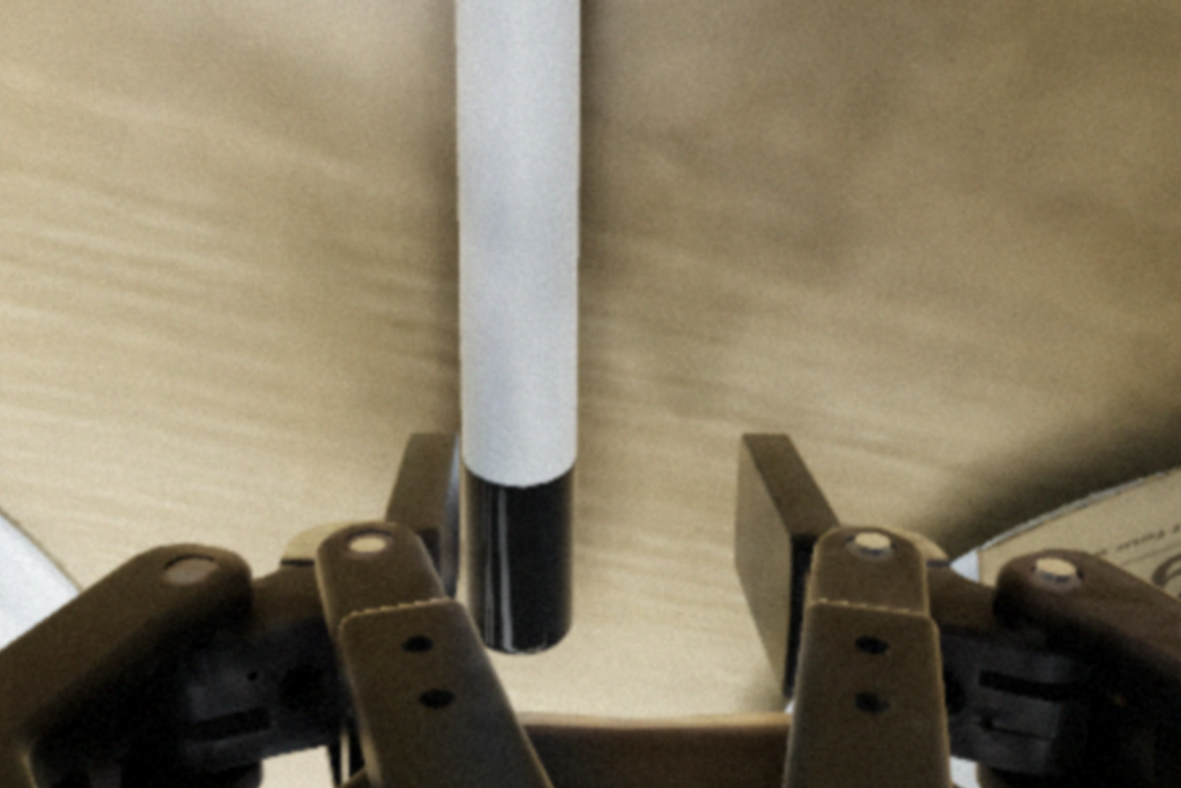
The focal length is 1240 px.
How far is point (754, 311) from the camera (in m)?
0.198
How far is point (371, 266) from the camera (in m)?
0.193
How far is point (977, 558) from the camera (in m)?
0.205
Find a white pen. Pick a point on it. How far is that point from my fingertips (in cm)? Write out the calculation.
Where the fingertips would meet: at (596, 488), depth ≈ 18.5 cm
White pen: at (510, 140), depth ≈ 16.5 cm
Ahead = object depth - fingertip depth = 16.5 - 18.5 = -2.0 cm
Right of the fingertips ≈ -1.3 cm
Down from the fingertips ≈ -4.8 cm
Distance = √(ahead² + right² + down²) = √((-2.0)² + (-1.3)² + (-4.8)²) = 5.4 cm
